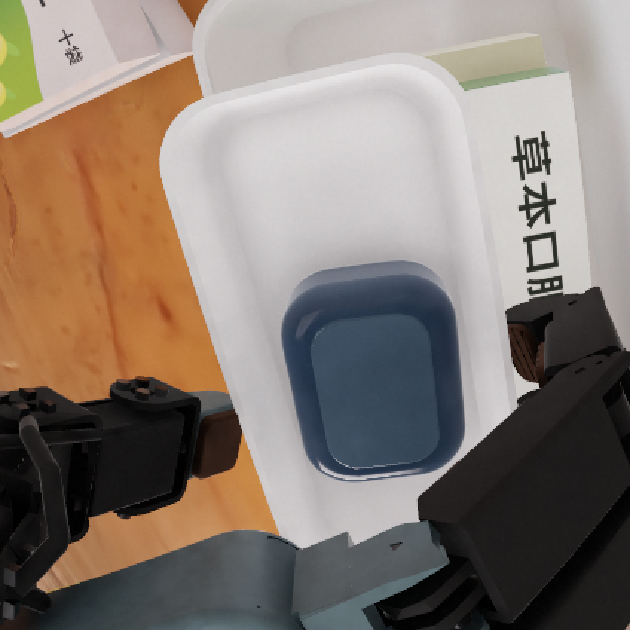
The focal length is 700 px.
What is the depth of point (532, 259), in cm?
27.5
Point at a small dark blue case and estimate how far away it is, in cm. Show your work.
Position in the image: (364, 393)
Edges: (290, 381), (460, 360)
Size in the image = √((460 − 290)² + (381 − 360)²) = 171 px
Actual size ≈ 4.7 cm
Distance from the camera = focal length × actual size ÷ size in the image = 700 × 4.7 ÷ 171 = 19.2 cm
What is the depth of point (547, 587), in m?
0.11
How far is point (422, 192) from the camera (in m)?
0.19
